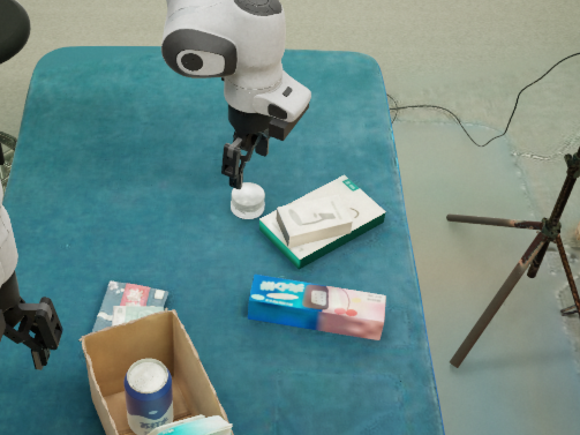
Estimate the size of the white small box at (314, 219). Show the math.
Real span ~ 11.5 cm
Edge pixels: (280, 228), (347, 212)
Span in pixels = sqrt((347 - 280)**2 + (228 - 212)**2) = 69 px
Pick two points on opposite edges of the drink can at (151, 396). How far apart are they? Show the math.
Real span ~ 6.3 cm
Edge pixels: (125, 399), (172, 395)
Span in pixels = sqrt((172 - 125)**2 + (399 - 395)**2) = 47 px
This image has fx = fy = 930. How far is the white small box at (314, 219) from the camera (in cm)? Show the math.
Distance = focal length * real span / span in pixels = 930 * 11.5 / 69 = 155.0 cm
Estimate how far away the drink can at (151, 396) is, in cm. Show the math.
Distance = focal length * real span / span in pixels = 930 * 6.3 / 47 = 124.7 cm
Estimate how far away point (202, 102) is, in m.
1.81
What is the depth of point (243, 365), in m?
1.39
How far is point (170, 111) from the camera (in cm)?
178.9
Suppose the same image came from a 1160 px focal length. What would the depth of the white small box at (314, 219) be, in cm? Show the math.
Distance = focal length * real span / span in pixels = 1160 * 11.5 / 69 = 193.3 cm
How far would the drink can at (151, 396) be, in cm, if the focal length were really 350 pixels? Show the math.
Distance = focal length * real span / span in pixels = 350 * 6.3 / 47 = 46.9 cm
